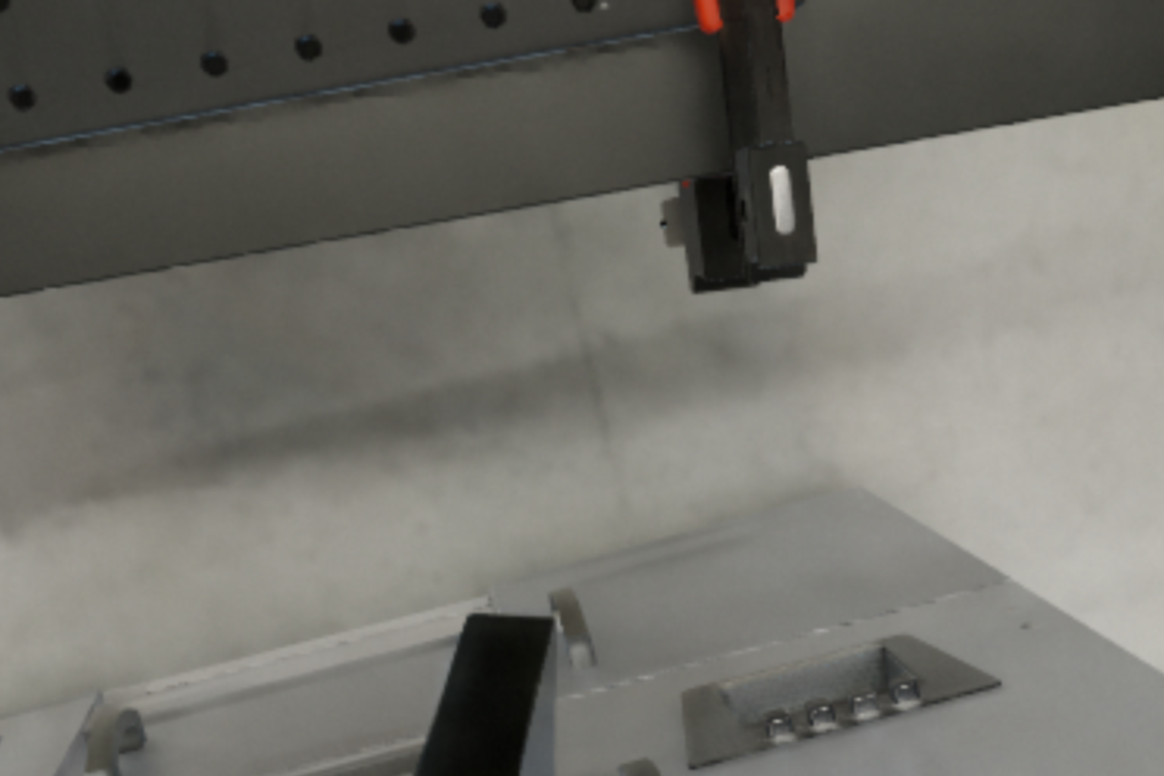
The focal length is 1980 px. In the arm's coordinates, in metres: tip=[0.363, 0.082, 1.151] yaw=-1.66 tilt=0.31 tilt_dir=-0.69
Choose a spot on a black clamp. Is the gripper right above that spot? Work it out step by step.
Black clamp: pixel (777, 239)
Where the gripper would land: (467, 251)
Offset right in the image ≈ 0.048 m
Offset up in the image ≈ 0.028 m
Image right, in the arm's axes = (cos(yaw), sin(yaw)) = (cos(-1.66), sin(-1.66)) = (-0.089, -0.996)
Image up, in the arm's axes = (-sin(yaw), cos(yaw)) = (0.996, -0.089)
Move = offset right × image right + offset up × image up = 0.048 × (-0.089, -0.996) + 0.028 × (0.996, -0.089) = (0.024, -0.050) m
New position = tip + move = (0.363, 0.082) + (0.024, -0.050) = (0.387, 0.032) m
Distance to move = √(0.024² + (-0.050)²) = 0.055 m
Lined up (within 0.02 m)? 0.055 ≥ 0.02, so no
